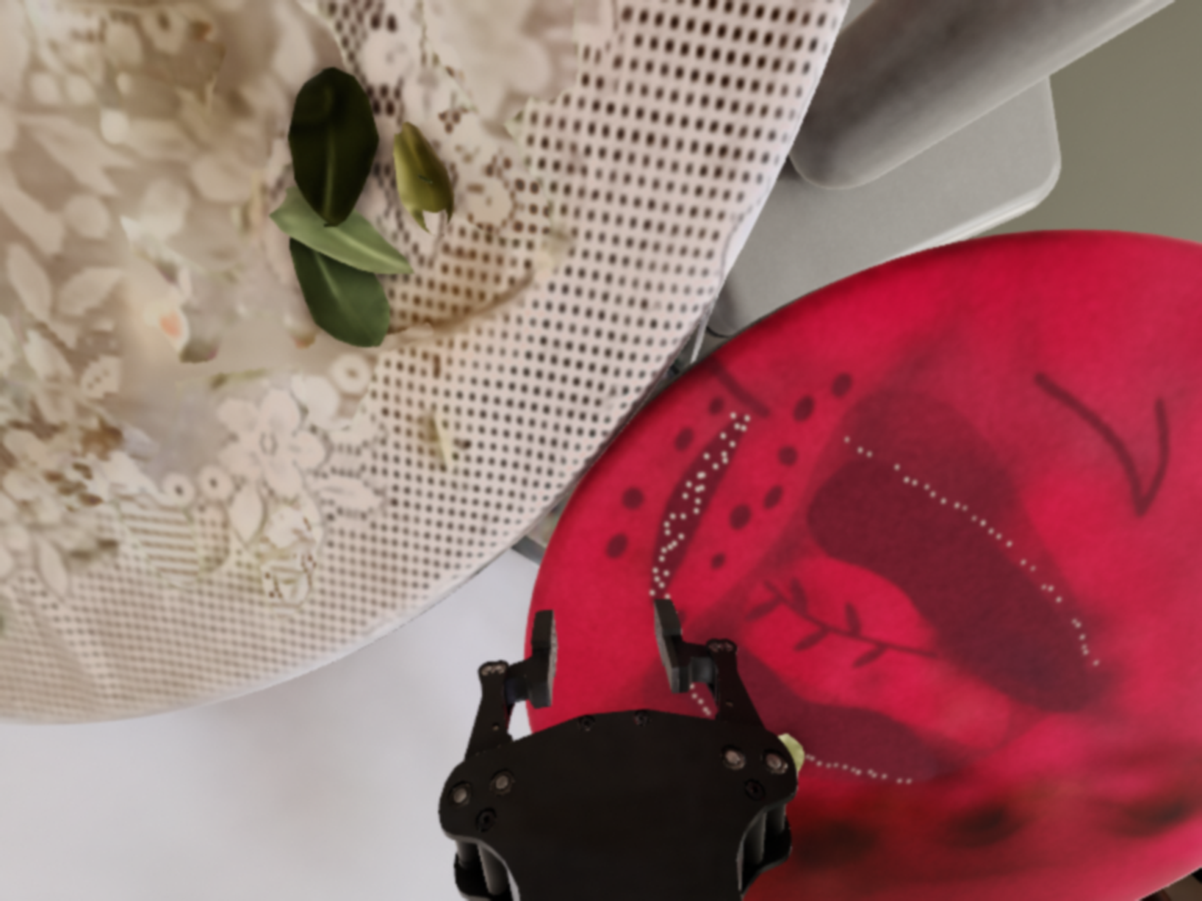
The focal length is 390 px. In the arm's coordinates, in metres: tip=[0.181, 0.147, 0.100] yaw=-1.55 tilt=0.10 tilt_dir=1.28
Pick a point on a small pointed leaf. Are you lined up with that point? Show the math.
Small pointed leaf: at (370, 243)
Spot straight below the gripper: (608, 551)
Offset right in the image: about -0.102 m
Offset up in the image: about 0.170 m
Image right, in the arm's axes = (cos(yaw), sin(yaw)) = (cos(-1.55), sin(-1.55)) = (0.021, -1.000)
Image up, in the arm's axes = (-sin(yaw), cos(yaw)) = (1.000, 0.021)
Move = offset right * image right + offset up * image up = -0.102 * (0.021, -1.000) + 0.170 * (1.000, 0.021) = (0.168, 0.106) m
New position = tip + move = (0.181, 0.147) + (0.168, 0.106) = (0.349, 0.253) m
Length of the move = sqrt(0.168^2 + 0.106^2) = 0.199 m
Lined up (within 0.02 m)? 0.199 >= 0.02, so no
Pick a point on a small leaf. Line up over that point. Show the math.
Small leaf: at (413, 172)
Spot straight below the gripper: (608, 551)
Offset right in the image: about -0.077 m
Offset up in the image: about 0.198 m
Image right, in the arm's axes = (cos(yaw), sin(yaw)) = (cos(-1.55), sin(-1.55)) = (0.021, -1.000)
Image up, in the arm's axes = (-sin(yaw), cos(yaw)) = (1.000, 0.021)
Move = offset right * image right + offset up * image up = -0.077 * (0.021, -1.000) + 0.198 * (1.000, 0.021) = (0.196, 0.081) m
New position = tip + move = (0.181, 0.147) + (0.196, 0.081) = (0.377, 0.228) m
Length of the move = sqrt(0.196^2 + 0.081^2) = 0.212 m
Already lined up (within 0.02 m)? 0.212 >= 0.02, so no
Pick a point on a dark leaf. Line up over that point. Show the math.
Dark leaf: at (334, 158)
Spot straight below the gripper: (608, 551)
Offset right in the image: about -0.108 m
Offset up in the image: about 0.202 m
Image right, in the arm's axes = (cos(yaw), sin(yaw)) = (cos(-1.55), sin(-1.55)) = (0.021, -1.000)
Image up, in the arm's axes = (-sin(yaw), cos(yaw)) = (1.000, 0.021)
Move = offset right * image right + offset up * image up = -0.108 * (0.021, -1.000) + 0.202 * (1.000, 0.021) = (0.200, 0.112) m
New position = tip + move = (0.181, 0.147) + (0.200, 0.112) = (0.381, 0.259) m
Length of the move = sqrt(0.200^2 + 0.112^2) = 0.229 m
Already lined up (within 0.02 m)? 0.229 >= 0.02, so no
